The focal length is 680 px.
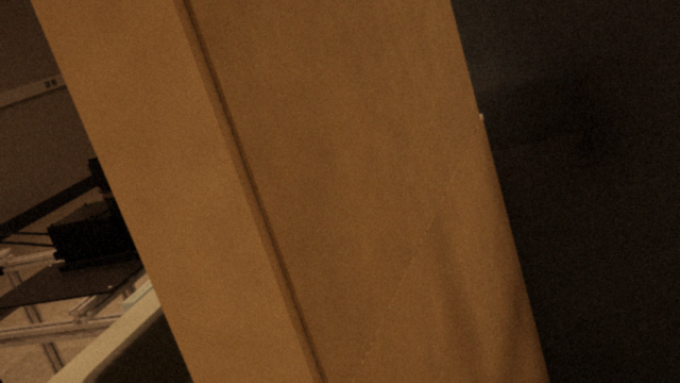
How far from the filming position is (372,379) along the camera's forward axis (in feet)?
1.427

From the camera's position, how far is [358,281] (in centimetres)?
44.2

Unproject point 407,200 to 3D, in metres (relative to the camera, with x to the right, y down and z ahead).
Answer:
(0.056, 0.007, 0.564)

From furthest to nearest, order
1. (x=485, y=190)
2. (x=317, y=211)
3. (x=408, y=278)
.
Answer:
(x=485, y=190)
(x=408, y=278)
(x=317, y=211)

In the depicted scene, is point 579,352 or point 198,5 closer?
point 198,5

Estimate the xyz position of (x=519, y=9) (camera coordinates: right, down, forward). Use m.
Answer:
(0.267, -0.272, 1.015)

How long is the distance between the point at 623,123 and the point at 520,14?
8.84 inches

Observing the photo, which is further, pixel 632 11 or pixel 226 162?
pixel 632 11

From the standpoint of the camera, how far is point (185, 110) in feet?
1.093

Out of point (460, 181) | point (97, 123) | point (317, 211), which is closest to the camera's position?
point (97, 123)

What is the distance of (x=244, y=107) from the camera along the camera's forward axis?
1.146 feet

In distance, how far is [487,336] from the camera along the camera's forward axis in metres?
0.729

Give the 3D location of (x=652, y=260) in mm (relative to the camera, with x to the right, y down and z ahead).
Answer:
(488, 107, 1060)

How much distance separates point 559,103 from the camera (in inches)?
40.81

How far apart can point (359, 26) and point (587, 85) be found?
1.967 feet

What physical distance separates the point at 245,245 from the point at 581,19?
804 millimetres

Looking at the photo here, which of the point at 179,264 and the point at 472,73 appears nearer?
the point at 179,264

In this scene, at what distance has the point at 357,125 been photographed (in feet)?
1.609

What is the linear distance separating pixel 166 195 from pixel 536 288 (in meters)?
0.903

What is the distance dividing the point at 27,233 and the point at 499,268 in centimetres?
69.2

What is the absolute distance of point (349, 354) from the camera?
16.14 inches

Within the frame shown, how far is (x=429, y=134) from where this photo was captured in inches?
26.08

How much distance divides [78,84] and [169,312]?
134 millimetres
